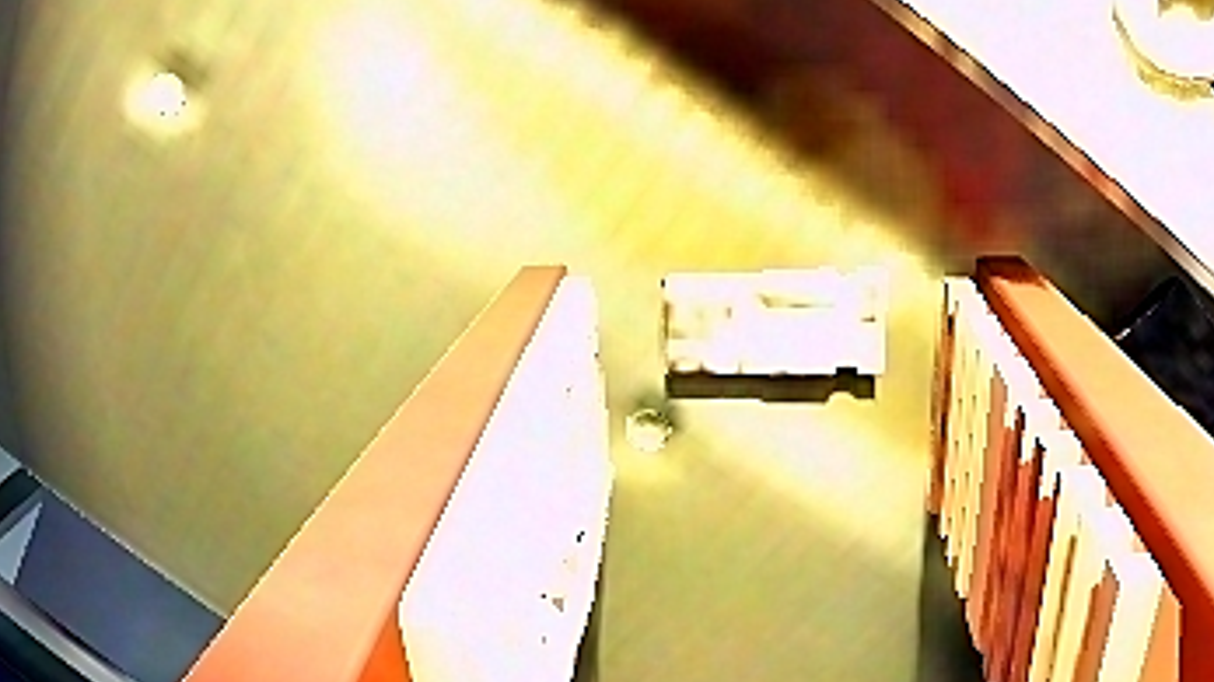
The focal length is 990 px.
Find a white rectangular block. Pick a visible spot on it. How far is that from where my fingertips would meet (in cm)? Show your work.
Where the fingertips would meet: at (773, 392), depth ≈ 8.0 cm
White rectangular block: at (753, 327), depth ≈ 7.5 cm
Forward = object depth − fingertip depth = 7.5 − 8.0 = -0.5 cm
Right of the fingertips ≈ -0.2 cm
Down from the fingertips ≈ -0.5 cm
Straight-line distance = √(forward² + right² + down²) = √((-0.5)² + (-0.2)² + (-0.5)²) = 0.7 cm
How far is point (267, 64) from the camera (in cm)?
7.2
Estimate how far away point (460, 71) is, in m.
0.073
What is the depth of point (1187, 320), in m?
0.074
